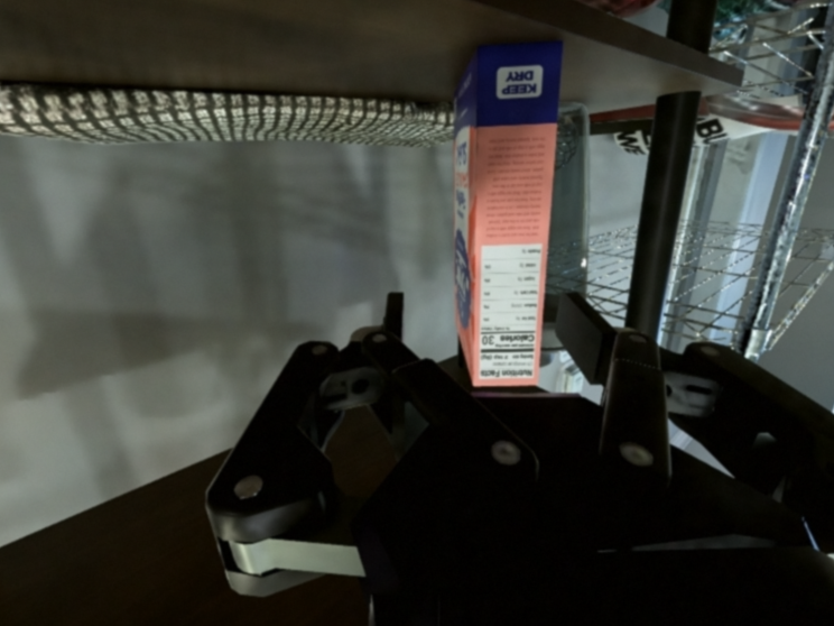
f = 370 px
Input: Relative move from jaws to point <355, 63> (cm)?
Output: left 5.8 / up 10.3 / forward 4.9
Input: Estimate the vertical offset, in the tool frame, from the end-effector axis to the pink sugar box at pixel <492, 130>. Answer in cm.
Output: up 7.4
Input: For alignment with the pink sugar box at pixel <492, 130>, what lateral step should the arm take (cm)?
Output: right 0.5
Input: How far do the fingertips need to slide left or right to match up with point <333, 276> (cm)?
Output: left 14.7
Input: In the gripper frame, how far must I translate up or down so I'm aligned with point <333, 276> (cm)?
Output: down 13.6
